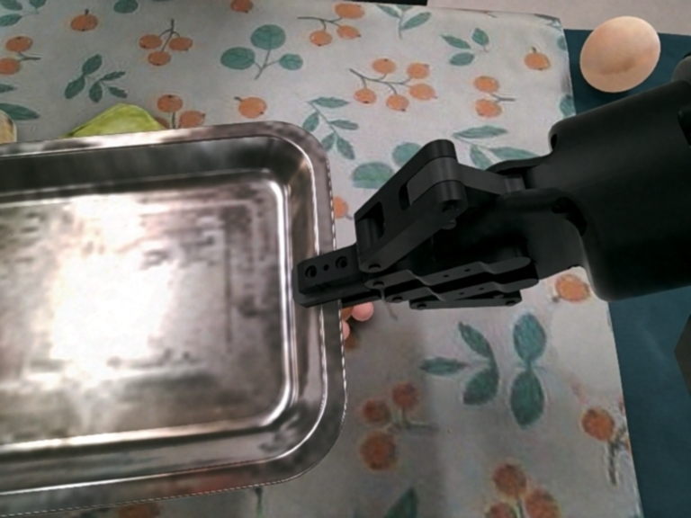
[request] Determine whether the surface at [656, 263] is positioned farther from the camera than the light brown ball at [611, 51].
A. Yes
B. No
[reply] B. No
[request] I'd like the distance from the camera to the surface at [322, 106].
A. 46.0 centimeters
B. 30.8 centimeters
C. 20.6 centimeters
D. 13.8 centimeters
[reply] A. 46.0 centimeters
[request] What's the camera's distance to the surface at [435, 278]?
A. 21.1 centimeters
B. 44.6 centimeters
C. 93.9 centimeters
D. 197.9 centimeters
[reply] A. 21.1 centimeters
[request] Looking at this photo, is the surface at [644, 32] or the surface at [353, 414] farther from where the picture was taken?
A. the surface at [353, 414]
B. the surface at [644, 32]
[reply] B. the surface at [644, 32]
